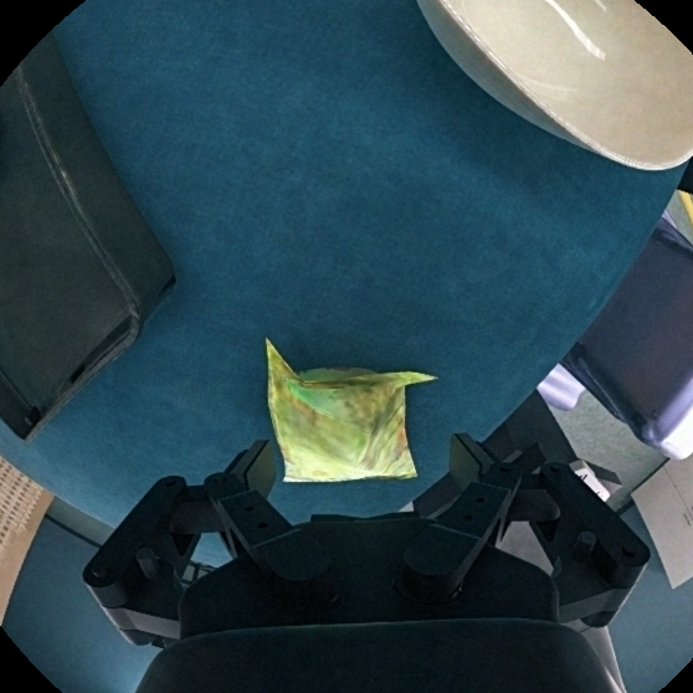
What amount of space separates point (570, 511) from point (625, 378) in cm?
27.9

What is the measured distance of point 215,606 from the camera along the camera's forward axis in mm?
43

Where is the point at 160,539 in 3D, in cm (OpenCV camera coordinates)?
(-5.4, 5.5, 6.6)

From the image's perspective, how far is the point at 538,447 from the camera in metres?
0.201

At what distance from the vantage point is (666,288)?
195 mm

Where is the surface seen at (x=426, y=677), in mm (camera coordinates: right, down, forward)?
(6, 27, 14)

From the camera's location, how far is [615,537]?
45mm

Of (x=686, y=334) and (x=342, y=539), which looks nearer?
(x=342, y=539)

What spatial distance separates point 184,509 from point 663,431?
0.367m

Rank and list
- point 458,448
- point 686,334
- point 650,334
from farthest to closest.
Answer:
point 650,334
point 686,334
point 458,448

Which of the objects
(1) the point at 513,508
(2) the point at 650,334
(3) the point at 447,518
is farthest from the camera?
(2) the point at 650,334

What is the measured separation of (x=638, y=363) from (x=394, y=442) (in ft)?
0.908

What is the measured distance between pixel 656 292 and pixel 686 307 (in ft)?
0.144

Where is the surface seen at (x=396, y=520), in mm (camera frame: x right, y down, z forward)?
(13, 47, 74)

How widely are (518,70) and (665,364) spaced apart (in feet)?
0.954

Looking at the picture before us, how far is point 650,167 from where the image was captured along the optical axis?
46 mm

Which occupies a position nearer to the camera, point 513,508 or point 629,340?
point 513,508

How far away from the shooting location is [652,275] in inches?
8.44

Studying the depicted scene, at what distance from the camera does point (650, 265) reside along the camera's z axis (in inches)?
8.62

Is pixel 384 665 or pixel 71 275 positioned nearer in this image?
pixel 384 665

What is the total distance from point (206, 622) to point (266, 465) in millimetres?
90

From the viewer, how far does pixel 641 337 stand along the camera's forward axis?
0.219 metres

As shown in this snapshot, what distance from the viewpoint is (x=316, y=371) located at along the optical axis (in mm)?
154
